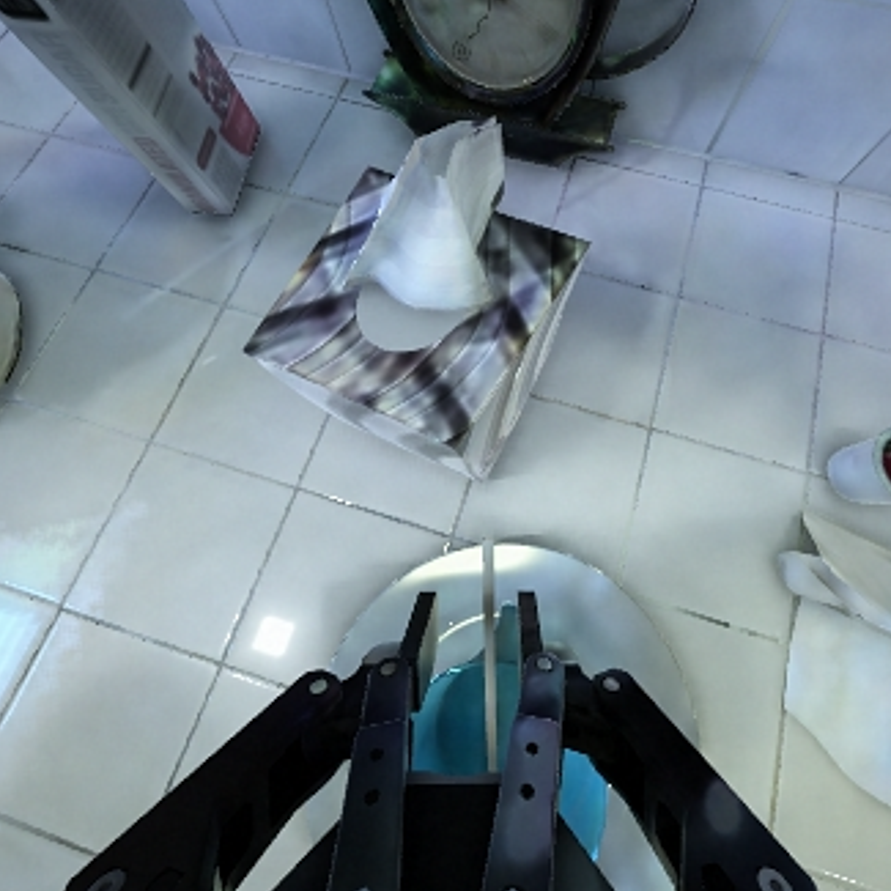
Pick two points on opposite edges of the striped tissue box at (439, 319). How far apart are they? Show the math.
True size: about 12.5 cm
Opposite edges: (307, 260), (542, 365)
Apparent size = sqrt((542 - 307)^2 + (365 - 260)^2) = 257 px
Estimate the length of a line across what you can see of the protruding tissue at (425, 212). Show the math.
True size: about 6.4 cm
Opposite edges: (416, 309), (434, 131)
Apparent size = sqrt((434 - 416)^2 + (309 - 131)^2) = 179 px
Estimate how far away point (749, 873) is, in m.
0.075
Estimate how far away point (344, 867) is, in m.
0.072
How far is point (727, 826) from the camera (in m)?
0.082
